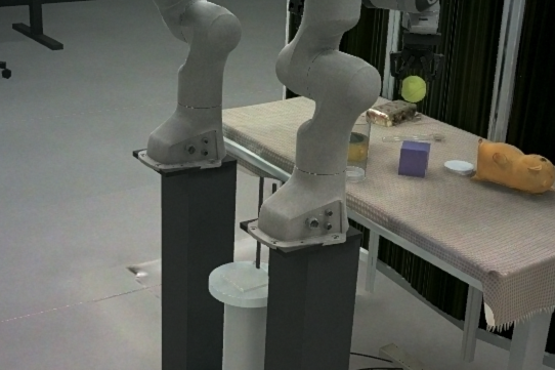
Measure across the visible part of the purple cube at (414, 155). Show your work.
Real size ≈ 9.2 cm
Edge pixels: (412, 176), (416, 141)
Size in pixels = √((416 − 412)² + (176 − 141)²) = 35 px
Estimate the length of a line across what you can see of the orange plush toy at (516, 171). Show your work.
Real size ≈ 9.2 cm
Edge pixels: (512, 188), (521, 151)
Size in pixels = √((521 − 512)² + (188 − 151)²) = 38 px
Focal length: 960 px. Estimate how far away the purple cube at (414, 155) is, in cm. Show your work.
Depth = focal length × real size / size in pixels = 960 × 9.2 / 35 = 252.3 cm
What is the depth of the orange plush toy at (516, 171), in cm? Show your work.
Depth = focal length × real size / size in pixels = 960 × 9.2 / 38 = 232.4 cm
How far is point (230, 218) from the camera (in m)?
2.495
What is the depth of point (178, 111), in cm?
236.5
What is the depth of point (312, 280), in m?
2.045
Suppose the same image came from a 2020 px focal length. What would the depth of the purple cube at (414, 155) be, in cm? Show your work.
Depth = focal length × real size / size in pixels = 2020 × 9.2 / 35 = 531.0 cm
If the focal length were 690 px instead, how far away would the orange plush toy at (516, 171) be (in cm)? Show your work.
Depth = focal length × real size / size in pixels = 690 × 9.2 / 38 = 167.1 cm
